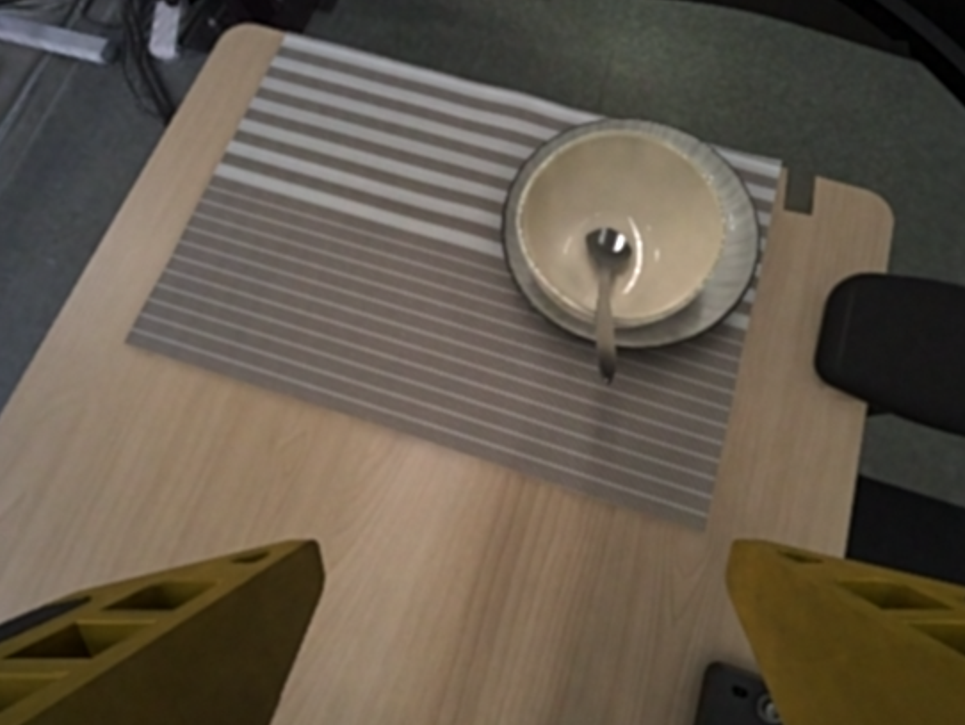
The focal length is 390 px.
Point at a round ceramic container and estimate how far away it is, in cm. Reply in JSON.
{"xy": [602, 187], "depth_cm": 27.2}
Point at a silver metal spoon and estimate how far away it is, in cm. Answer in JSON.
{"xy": [616, 246], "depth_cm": 28.1}
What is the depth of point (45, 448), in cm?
28.1
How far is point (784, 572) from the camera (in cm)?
7.3
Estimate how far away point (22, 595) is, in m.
0.26
